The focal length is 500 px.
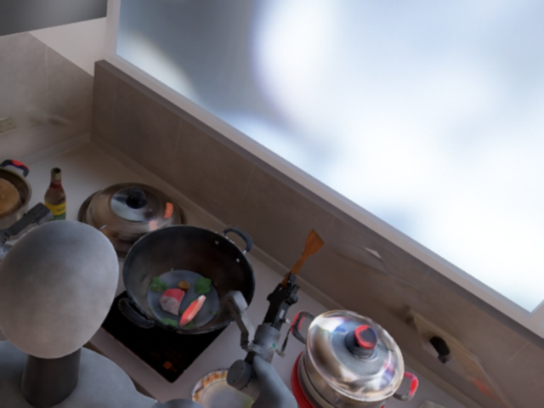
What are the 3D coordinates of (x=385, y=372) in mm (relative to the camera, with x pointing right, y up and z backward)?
(279, -414, -1221)

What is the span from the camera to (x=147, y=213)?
159.6cm

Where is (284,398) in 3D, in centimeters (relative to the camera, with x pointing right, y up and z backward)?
(2.4, -38.5, -98.7)

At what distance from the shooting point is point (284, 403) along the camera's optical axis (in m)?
0.98

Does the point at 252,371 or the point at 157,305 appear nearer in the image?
the point at 252,371

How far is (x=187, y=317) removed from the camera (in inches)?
52.94

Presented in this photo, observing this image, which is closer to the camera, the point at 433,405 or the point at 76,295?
the point at 76,295

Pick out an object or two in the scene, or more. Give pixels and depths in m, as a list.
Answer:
- brown spatula [316,241]: 1.297 m
- black wok [222,263]: 1.463 m
- pink chunk [172,298]: 1.366 m

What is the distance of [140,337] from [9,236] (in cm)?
40.7

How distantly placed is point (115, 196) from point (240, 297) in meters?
0.73

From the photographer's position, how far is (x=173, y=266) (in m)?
1.46

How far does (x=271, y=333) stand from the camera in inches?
44.02

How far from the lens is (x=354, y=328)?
4.246 feet

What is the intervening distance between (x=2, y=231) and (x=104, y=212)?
1.494 ft

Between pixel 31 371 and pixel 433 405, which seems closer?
pixel 31 371

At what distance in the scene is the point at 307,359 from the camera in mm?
1281

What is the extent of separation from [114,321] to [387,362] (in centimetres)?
70.9

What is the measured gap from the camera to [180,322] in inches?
52.52
